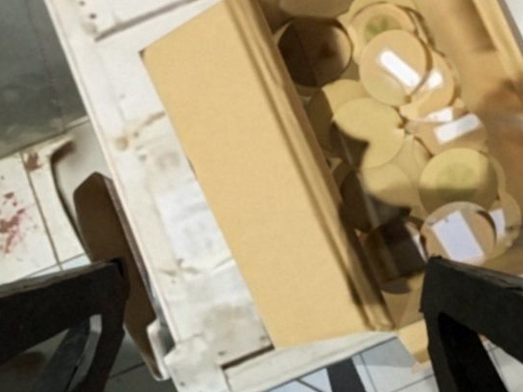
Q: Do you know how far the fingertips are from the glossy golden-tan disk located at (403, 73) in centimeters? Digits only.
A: 22.8
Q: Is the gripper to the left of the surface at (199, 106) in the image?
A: No.
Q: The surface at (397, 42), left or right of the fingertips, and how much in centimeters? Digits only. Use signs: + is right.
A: 8.1
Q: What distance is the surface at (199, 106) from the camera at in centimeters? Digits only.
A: 24.7
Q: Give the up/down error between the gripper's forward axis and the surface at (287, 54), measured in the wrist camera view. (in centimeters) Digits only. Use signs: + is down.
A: -4.7
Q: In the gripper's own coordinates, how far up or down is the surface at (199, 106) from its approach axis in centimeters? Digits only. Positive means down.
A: -1.5
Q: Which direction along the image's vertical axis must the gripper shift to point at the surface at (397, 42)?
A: up
